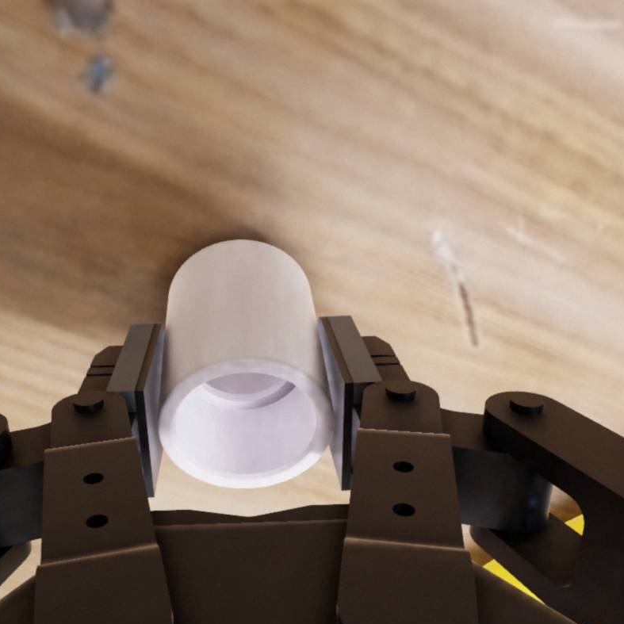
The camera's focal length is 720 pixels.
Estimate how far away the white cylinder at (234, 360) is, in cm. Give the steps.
Real span ~ 5.4 cm
Edges: (213, 244), (257, 487)
Apparent span = sqrt((257 - 213)**2 + (487 - 244)**2) = 247 px
Depth = focal length * real span / apparent span = 720 * 5.4 / 247 = 15.7 cm
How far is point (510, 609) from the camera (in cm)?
7.3
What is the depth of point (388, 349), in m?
0.146
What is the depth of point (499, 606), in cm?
7.4
